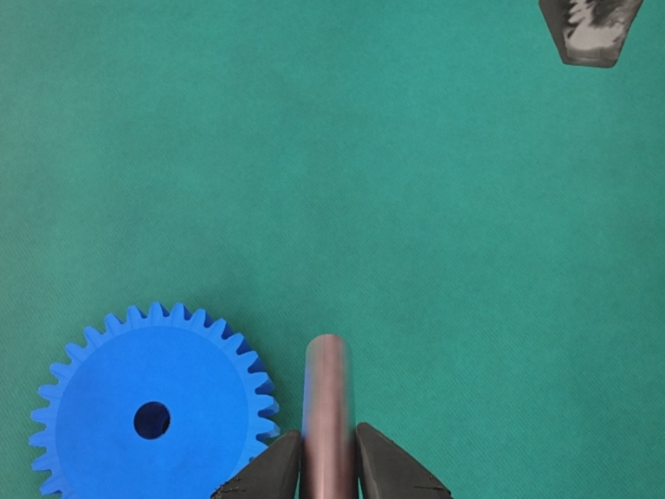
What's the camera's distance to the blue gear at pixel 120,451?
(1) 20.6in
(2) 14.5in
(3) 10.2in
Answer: 3
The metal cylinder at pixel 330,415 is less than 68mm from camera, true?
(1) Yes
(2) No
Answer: 2
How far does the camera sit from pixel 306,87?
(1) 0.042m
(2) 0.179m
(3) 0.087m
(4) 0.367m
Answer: 4
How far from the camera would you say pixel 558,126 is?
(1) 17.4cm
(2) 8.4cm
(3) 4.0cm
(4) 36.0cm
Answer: 4
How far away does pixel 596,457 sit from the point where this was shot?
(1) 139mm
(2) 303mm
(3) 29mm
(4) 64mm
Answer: 2
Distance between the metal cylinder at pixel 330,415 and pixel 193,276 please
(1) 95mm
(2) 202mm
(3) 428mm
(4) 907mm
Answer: 2
